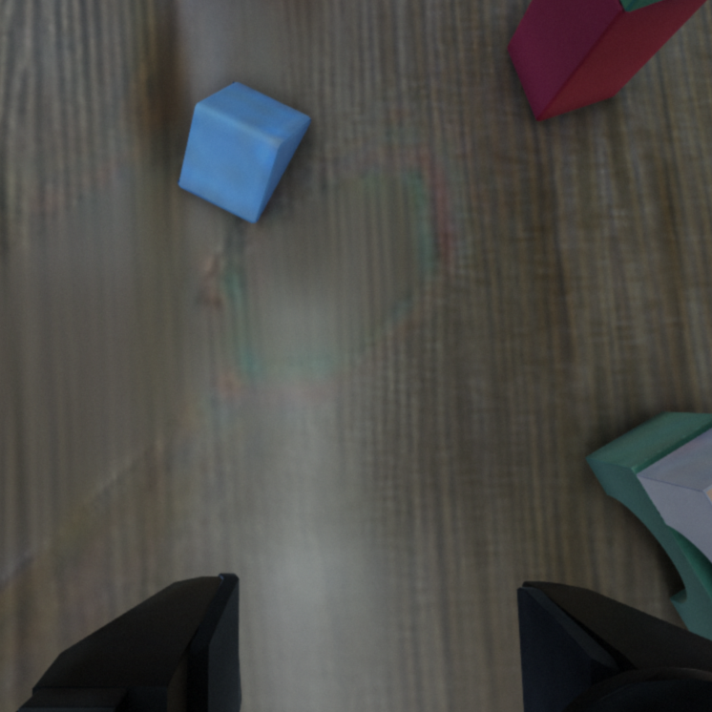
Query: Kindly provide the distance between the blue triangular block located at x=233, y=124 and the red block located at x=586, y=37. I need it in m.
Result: 0.102 m.
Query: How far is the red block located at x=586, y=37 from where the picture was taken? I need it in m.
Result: 0.164 m.
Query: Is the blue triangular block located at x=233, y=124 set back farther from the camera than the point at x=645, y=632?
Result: Yes.
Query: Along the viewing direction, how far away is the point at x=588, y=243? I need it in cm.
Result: 20.6 cm.
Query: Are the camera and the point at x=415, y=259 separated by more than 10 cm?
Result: Yes.
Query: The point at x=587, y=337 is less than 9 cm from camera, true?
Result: No.
